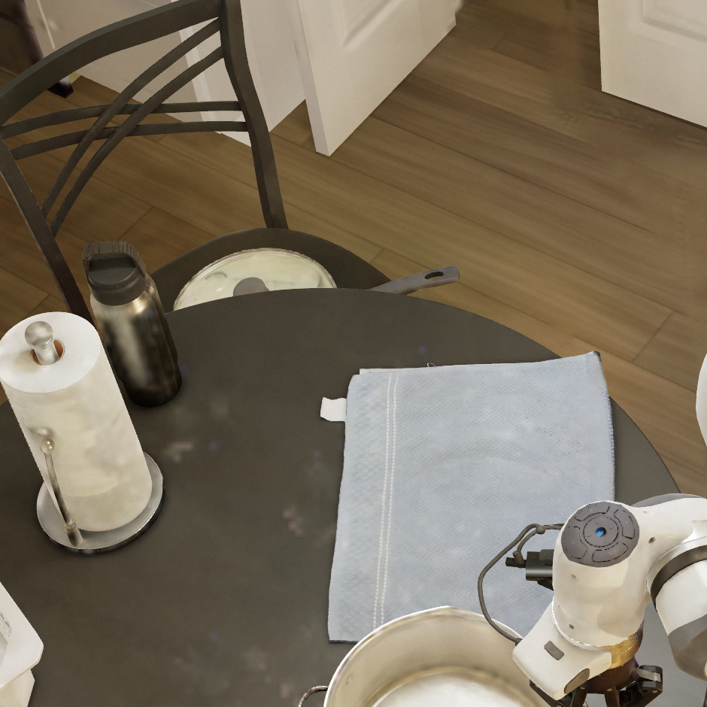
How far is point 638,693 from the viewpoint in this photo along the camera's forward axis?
1804 mm

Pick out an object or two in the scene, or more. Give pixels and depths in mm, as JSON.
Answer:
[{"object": "pan", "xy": [396, 287], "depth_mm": 2682}, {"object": "silver paper towel holder", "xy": [58, 532], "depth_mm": 2223}, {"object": "metallic water bottle", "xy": [131, 355], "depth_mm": 2259}, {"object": "chair", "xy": [361, 278], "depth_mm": 2824}]

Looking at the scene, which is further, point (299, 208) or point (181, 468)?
point (299, 208)

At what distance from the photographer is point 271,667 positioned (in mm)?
2069

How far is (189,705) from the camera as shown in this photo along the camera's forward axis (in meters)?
2.052

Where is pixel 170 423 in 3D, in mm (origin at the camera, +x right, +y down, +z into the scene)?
(-246, 93, 2331)

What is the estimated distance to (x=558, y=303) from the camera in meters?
3.363

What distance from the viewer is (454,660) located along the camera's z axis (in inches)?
79.79

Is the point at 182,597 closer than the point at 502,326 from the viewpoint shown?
Yes

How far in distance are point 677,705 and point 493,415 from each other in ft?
1.522

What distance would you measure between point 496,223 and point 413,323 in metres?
1.182

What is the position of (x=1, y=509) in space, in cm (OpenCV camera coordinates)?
(-46.1, 20.5, 227.7)

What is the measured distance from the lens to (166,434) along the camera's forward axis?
2319 millimetres

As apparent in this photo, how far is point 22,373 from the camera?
2030 millimetres

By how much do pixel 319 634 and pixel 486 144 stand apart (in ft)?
5.899

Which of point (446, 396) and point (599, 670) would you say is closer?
point (599, 670)

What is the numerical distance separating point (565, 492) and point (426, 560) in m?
0.195

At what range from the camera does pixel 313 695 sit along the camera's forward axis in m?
2.038
